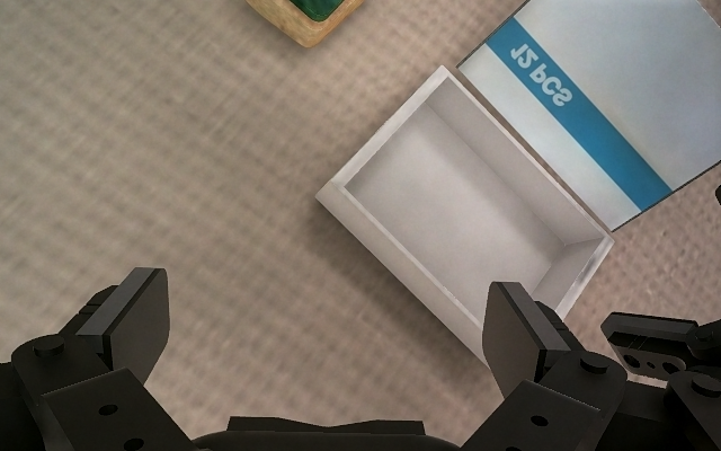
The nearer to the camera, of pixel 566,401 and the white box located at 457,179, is pixel 566,401.
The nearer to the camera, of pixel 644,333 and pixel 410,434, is pixel 410,434.
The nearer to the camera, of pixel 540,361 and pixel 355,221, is pixel 540,361.
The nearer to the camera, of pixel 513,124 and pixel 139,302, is pixel 139,302.
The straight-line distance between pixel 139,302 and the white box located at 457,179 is 22.4 cm.
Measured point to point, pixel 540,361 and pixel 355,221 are 17.0 cm apart.
